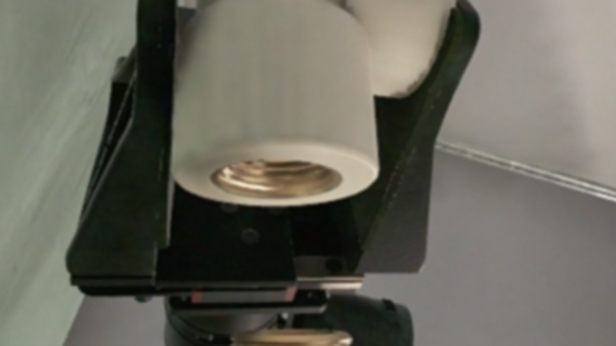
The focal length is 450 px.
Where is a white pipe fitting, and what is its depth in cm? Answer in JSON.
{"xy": [321, 6], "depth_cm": 7.1}
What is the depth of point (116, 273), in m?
0.114
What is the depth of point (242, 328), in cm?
19.0
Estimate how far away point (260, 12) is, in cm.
6.8
